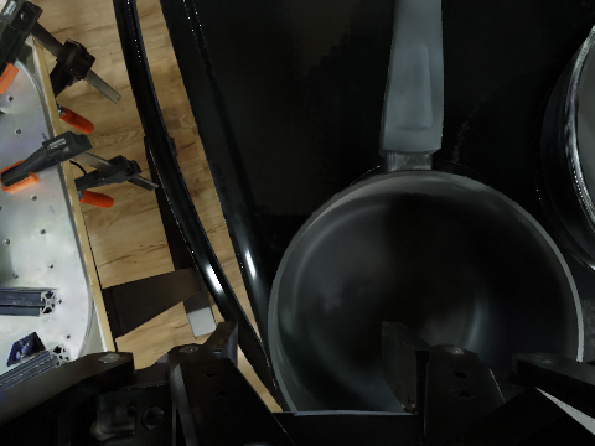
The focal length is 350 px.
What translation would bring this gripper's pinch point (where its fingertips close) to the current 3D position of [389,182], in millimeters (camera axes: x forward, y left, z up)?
(91, -56, 75)

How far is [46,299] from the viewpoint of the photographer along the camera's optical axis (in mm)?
360

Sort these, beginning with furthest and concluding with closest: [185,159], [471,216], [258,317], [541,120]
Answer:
1. [185,159]
2. [541,120]
3. [258,317]
4. [471,216]

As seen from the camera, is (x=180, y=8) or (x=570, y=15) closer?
(x=180, y=8)

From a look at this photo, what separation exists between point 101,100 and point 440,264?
1307 millimetres

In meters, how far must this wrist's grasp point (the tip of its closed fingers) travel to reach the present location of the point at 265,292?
0.154

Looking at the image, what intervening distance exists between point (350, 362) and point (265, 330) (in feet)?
0.241

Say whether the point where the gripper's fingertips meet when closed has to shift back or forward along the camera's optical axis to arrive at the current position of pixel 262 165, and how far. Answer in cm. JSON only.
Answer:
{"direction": "forward", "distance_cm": 16.6}

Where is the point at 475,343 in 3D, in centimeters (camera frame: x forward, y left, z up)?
(28.9, -14.4, -9.8)

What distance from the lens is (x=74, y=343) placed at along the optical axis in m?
0.375

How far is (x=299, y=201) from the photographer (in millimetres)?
306

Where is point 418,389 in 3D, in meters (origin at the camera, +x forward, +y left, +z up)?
(0.099, -0.034, -0.047)

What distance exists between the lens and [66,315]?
37.7 centimetres

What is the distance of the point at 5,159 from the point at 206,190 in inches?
32.22

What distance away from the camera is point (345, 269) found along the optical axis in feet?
0.957

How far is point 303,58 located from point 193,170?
3.159ft

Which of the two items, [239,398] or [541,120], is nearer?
[239,398]

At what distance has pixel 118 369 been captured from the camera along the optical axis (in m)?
0.080

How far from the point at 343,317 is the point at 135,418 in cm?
22.4

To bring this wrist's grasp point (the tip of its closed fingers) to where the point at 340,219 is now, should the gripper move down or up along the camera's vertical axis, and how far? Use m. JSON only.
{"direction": "up", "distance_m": 0.051}

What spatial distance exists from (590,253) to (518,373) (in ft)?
0.821

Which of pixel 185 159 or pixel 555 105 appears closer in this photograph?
pixel 555 105

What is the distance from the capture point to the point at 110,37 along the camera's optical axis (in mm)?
1223

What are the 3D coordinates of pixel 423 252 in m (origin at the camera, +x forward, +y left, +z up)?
(0.296, -0.104, -0.024)

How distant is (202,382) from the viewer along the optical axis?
0.200ft

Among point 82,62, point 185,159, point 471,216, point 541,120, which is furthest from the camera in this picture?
point 185,159

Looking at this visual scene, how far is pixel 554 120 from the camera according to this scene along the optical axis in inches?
10.28
